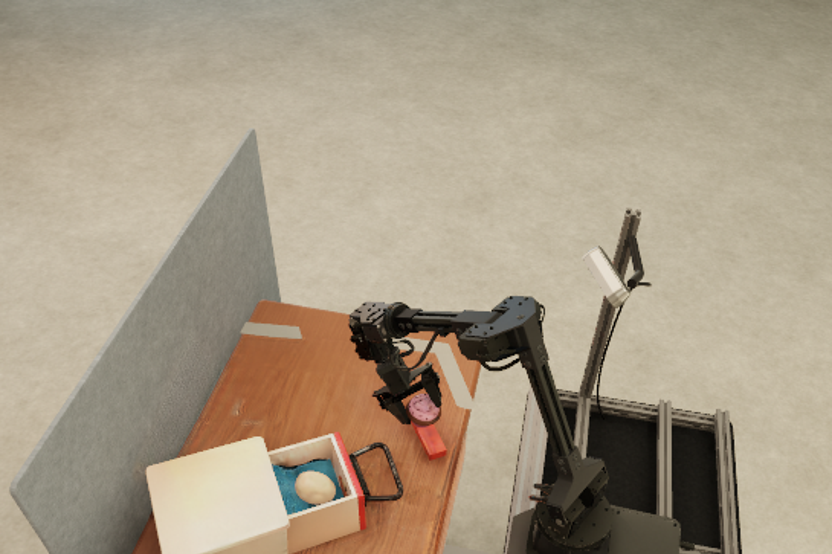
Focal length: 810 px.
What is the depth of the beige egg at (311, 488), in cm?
109.3
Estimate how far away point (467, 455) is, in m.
2.066
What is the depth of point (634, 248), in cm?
105.9
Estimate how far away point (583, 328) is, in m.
2.402
